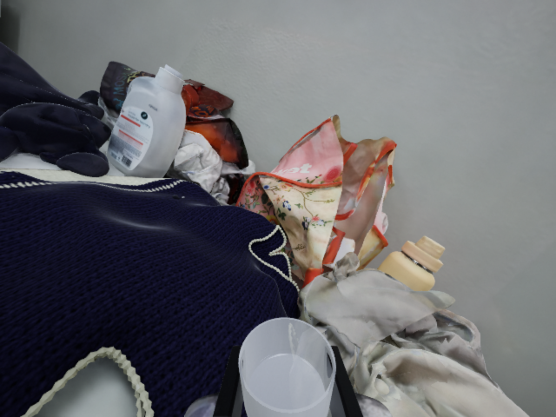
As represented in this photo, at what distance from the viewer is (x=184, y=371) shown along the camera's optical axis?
0.208 metres

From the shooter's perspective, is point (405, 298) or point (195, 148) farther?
point (195, 148)

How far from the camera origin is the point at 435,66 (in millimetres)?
637

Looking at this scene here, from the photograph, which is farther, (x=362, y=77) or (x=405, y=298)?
(x=362, y=77)

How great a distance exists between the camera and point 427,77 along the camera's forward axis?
646 millimetres

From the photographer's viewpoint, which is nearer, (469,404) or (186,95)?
(469,404)

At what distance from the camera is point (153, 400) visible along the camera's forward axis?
0.188 m

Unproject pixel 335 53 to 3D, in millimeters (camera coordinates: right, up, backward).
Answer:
(194, 520, -728)

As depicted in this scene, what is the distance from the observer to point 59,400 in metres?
0.181

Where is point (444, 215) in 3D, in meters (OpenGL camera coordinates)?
(0.504, -0.022, -0.659)

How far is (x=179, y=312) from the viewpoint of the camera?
0.232 m

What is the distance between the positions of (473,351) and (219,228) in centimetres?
42.2

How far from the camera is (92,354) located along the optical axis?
17.6cm

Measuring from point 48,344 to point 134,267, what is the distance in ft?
0.293

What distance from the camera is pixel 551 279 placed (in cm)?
58.6

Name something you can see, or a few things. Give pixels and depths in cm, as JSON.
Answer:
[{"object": "white laundry detergent jug", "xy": [159, 121], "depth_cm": 51.2}, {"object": "white crumpled cloth", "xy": [188, 154], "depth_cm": 58.7}]

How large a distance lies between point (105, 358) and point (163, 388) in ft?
0.252

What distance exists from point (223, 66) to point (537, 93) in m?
0.986
